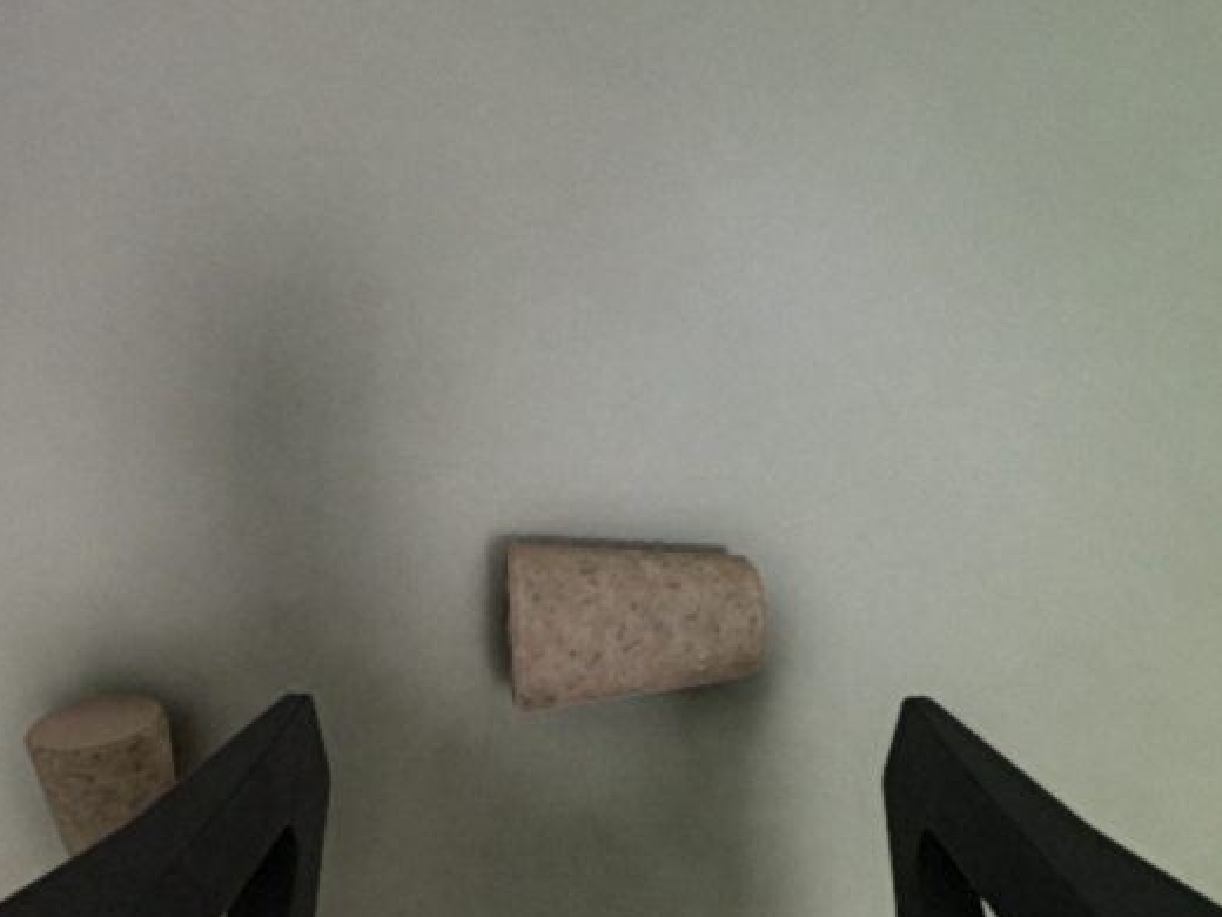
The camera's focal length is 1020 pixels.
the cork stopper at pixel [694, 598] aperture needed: 19 millimeters
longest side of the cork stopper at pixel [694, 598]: 34 millimeters
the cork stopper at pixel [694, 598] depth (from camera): 130 millimeters
